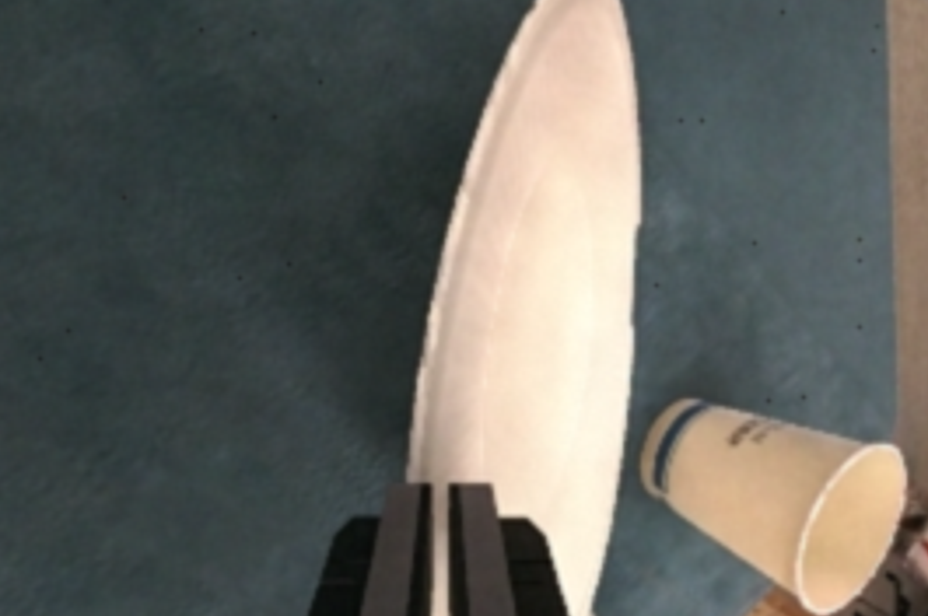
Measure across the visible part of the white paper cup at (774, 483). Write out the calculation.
Physical size ~ 5.9 cm
Edge pixels: (728, 546), (814, 430)
Apparent size = sqrt((814 - 728)**2 + (546 - 430)**2) = 144 px
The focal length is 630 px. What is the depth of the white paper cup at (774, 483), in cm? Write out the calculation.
Depth = focal length * physical size / apparent size = 630 * 5.9 / 144 = 25.8 cm
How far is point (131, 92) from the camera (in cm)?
15.8
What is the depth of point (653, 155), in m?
0.260
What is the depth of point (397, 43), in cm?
19.1
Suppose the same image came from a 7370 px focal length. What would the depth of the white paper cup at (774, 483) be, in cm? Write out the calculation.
Depth = focal length * physical size / apparent size = 7370 * 5.9 / 144 = 302.0 cm
